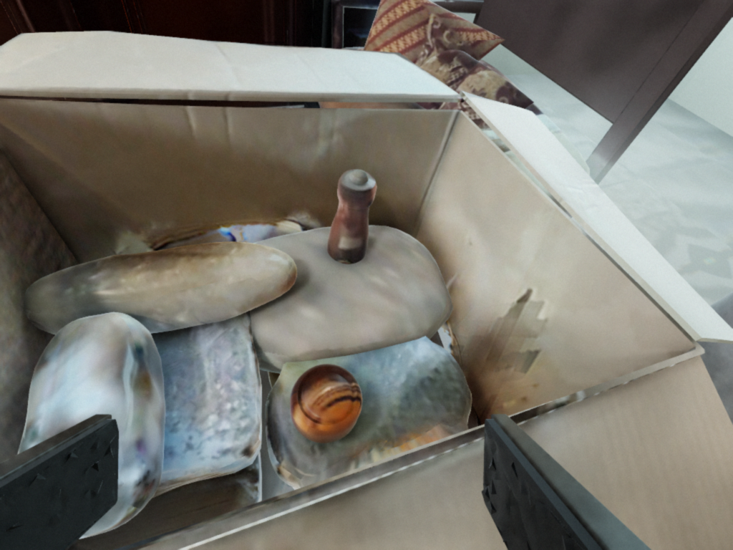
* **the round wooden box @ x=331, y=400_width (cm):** 6.5
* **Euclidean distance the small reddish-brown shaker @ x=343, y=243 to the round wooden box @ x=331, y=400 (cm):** 17.3
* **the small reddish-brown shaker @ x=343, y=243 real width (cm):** 4.5
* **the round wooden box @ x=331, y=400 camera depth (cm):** 32.9
